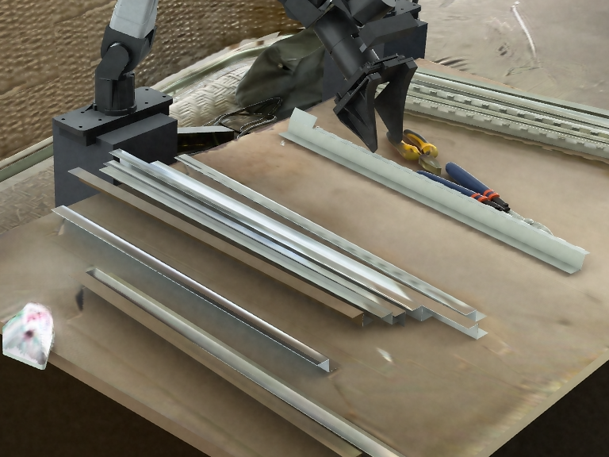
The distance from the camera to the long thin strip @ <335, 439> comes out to 1.4 meters.
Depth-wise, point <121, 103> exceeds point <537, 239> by 0.3 meters.
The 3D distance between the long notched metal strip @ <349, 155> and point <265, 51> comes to 1.2 meters.
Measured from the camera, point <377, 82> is 2.0 meters away.
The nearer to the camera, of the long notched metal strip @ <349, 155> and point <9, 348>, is point <9, 348>.
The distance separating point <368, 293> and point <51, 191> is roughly 1.3 meters.
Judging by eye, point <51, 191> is 2.9 meters from the camera.
